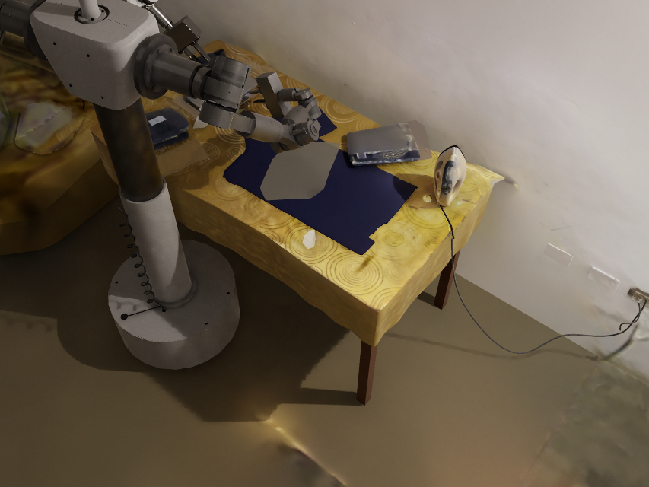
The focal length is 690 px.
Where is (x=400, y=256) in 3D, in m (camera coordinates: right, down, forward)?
(0.251, 0.044, 2.268)

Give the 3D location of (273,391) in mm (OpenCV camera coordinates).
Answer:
(-209, 606, 2830)

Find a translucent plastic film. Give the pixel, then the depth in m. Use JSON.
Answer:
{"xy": [194, 150], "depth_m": 2.560}

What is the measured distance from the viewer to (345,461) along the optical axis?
2648 millimetres

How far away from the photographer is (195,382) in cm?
285.6

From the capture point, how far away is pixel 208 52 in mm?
2947

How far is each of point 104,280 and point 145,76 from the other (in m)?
1.582

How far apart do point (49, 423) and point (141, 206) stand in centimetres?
104.8

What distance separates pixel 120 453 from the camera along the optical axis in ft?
8.749

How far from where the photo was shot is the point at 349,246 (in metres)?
2.287

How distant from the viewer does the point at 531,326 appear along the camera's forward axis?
9.935 ft

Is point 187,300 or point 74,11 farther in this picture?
point 187,300

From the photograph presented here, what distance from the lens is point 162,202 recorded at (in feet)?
7.728

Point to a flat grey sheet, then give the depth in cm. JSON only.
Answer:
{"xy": [291, 173], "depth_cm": 245.1}

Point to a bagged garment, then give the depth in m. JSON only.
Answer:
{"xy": [411, 138], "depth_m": 2.585}

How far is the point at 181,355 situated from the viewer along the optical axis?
276.1cm

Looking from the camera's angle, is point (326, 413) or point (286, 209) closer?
point (286, 209)

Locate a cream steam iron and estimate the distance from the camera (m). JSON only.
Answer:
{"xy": [449, 163], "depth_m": 2.247}

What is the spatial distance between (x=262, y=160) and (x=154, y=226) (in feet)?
1.492

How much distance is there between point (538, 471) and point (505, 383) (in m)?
0.378
